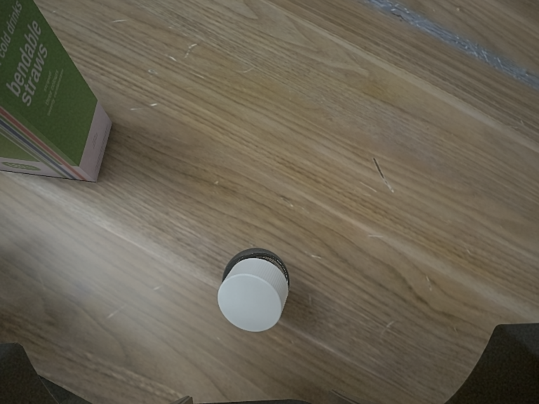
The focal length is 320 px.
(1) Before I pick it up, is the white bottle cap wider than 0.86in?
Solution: Yes
